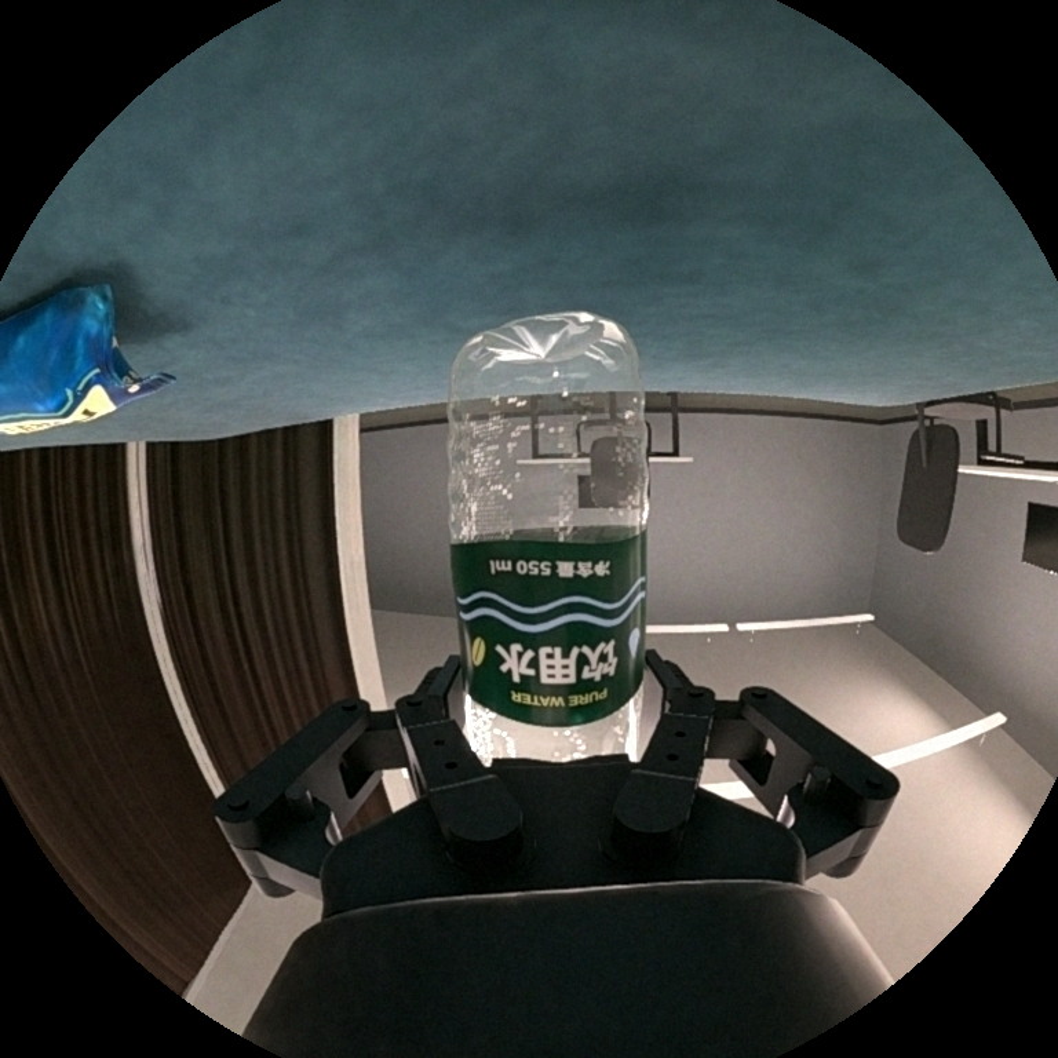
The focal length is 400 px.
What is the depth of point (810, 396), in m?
0.25
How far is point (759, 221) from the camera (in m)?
0.06
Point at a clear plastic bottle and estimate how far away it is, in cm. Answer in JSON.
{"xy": [575, 664], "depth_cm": 10.4}
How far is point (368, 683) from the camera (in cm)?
40.7
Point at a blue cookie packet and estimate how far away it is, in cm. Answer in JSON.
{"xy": [104, 376], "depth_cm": 6.0}
